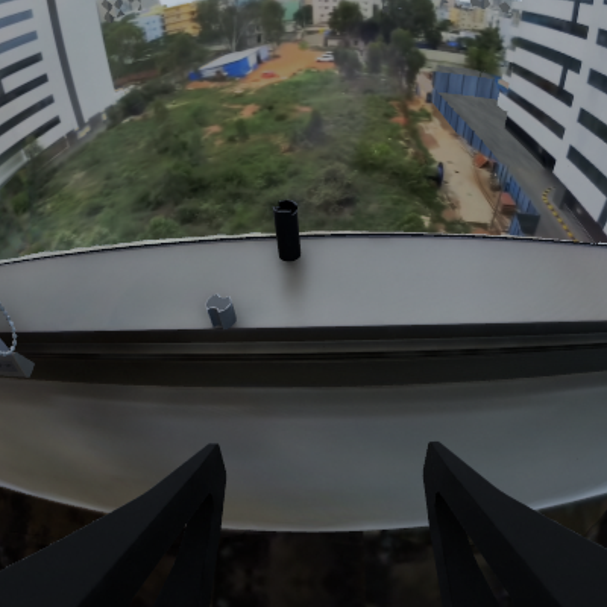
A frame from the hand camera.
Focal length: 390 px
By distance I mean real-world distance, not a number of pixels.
Q1. Please compute the straight-line distance between point column 276, row 584 and point column 252, row 592.
A1. 83 millimeters

Q2. Please compute the straight-line distance between point column 220, row 486 and point column 235, row 601.
A2. 1234 millimeters

Q3. Please compute the straight-line distance between point column 287, row 439 and point column 295, row 568.
A3. 779 millimeters

Q4. which is deeper point column 287, row 439 or point column 252, row 592
A4. point column 252, row 592

Q5. what depth is point column 235, row 601 at
A5. 945 millimeters

